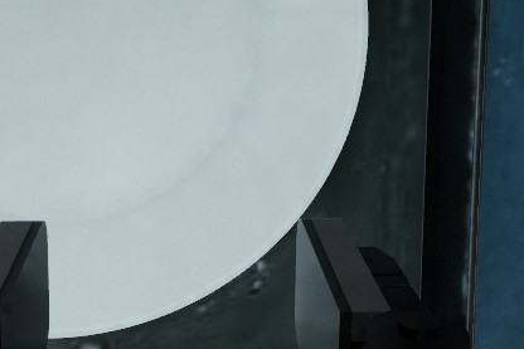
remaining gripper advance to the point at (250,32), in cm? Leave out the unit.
19.2
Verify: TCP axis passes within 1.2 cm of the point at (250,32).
no
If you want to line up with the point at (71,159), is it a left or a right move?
left
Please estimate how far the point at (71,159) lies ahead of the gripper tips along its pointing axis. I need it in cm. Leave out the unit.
17.7
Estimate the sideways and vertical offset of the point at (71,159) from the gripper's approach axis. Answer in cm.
3.7 left / 3.2 down
